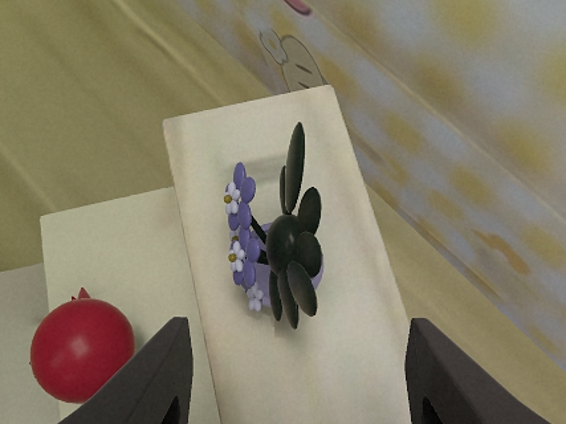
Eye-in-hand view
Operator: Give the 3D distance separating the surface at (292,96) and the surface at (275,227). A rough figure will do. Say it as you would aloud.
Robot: Seven centimetres.
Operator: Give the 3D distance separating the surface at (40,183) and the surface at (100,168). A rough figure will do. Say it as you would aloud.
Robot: Four centimetres.
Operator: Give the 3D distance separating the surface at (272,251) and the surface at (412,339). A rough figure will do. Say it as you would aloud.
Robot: Five centimetres.
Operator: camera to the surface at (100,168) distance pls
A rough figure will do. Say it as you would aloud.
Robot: Thirty-eight centimetres.
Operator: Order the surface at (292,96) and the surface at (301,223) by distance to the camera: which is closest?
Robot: The surface at (301,223).
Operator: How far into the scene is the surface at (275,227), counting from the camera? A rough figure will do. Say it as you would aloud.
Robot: Fifteen centimetres.
